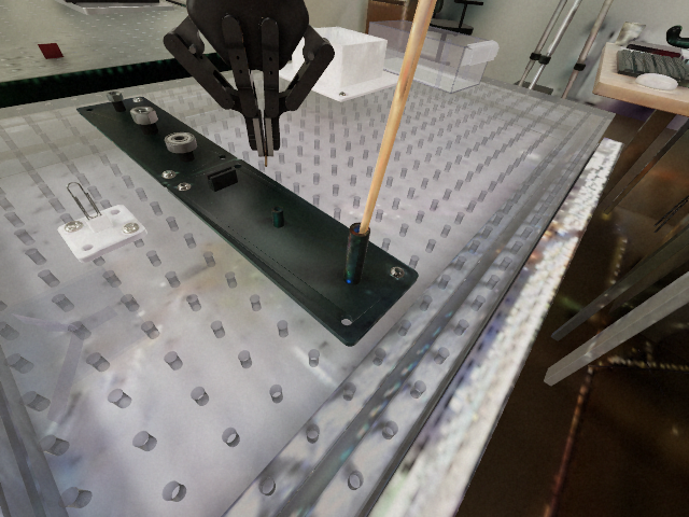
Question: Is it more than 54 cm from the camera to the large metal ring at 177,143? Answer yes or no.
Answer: no

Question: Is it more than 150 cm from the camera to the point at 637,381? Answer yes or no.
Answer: no

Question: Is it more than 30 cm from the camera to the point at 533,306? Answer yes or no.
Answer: no

